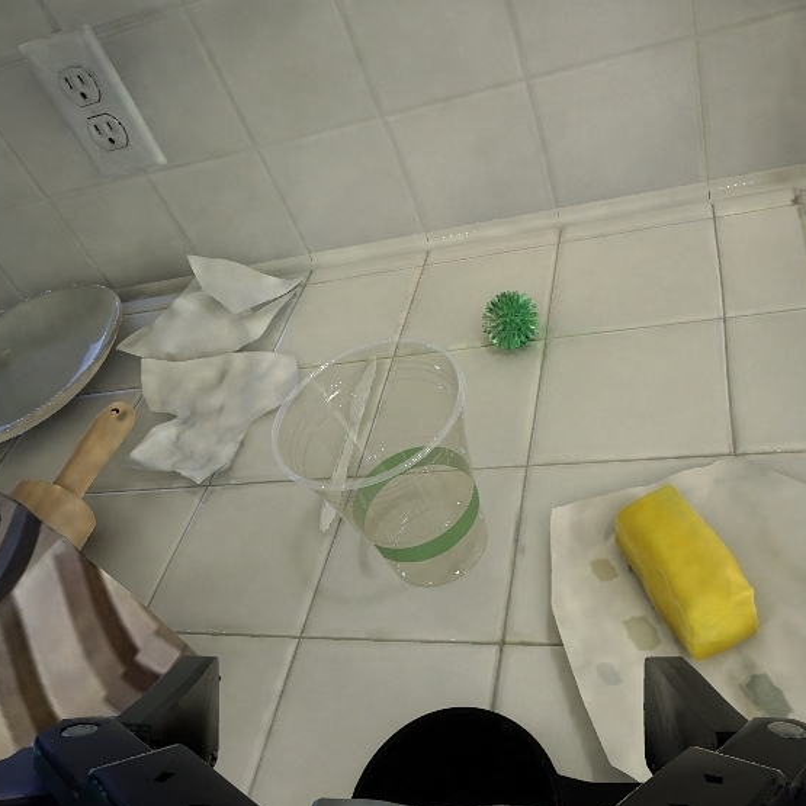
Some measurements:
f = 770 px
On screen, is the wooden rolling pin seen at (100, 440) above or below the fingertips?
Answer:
The wooden rolling pin seen at (100, 440) appears above the fingertips in the image.
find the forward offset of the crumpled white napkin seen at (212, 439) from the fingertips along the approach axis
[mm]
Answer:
About 382 mm, forward only.
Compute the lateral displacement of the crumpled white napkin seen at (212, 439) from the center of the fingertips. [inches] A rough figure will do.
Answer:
6 in to the left, more or less.
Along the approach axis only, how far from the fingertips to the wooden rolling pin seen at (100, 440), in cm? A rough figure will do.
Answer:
37 cm from the fingertips.
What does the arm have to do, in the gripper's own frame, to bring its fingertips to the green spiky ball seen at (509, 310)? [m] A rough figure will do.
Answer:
Using the gripper's own axes, the move from the fingertips to the green spiky ball seen at (509, 310) is 0.05 m to the right, 0.13 m up and 0.34 m forward.
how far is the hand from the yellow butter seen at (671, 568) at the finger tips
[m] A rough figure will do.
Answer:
Looks like 0.19 m.
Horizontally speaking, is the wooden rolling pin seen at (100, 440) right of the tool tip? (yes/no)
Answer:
No.
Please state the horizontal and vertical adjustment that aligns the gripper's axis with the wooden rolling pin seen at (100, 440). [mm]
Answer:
Move 226 mm to the left and 40 mm up.
